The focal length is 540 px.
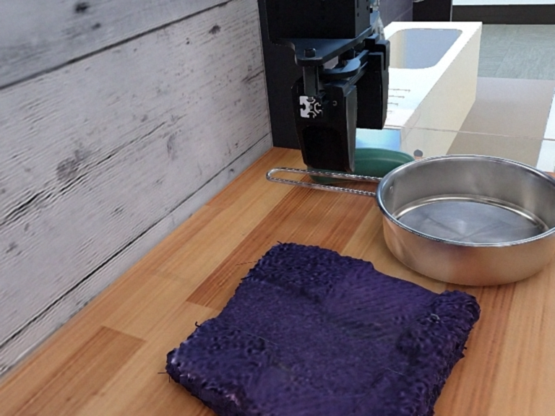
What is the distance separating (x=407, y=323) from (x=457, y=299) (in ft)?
0.09

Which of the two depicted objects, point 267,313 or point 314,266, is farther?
point 314,266

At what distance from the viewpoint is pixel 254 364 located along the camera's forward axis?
21.8cm

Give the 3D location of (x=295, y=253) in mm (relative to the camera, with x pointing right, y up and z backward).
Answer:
(10, -24, -282)

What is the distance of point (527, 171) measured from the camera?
1.008ft

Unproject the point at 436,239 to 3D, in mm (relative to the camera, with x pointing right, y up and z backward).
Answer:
(75, -15, -255)

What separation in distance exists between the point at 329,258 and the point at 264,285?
37 millimetres

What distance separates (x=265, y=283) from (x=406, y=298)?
68 mm

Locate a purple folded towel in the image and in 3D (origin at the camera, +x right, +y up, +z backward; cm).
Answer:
(321, 339), at (1.9, -5.6, -23.0)

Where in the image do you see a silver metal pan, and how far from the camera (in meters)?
(493, 237), 0.300 meters

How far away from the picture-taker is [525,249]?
0.832 ft

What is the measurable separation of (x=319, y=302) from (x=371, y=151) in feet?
0.47

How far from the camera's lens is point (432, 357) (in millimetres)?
212

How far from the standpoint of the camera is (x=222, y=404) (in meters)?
0.21

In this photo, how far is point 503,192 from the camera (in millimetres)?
325

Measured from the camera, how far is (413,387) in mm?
199

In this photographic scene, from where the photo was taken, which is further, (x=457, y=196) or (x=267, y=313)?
(x=457, y=196)

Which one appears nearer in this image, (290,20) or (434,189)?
(290,20)

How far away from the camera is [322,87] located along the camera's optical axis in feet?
0.82
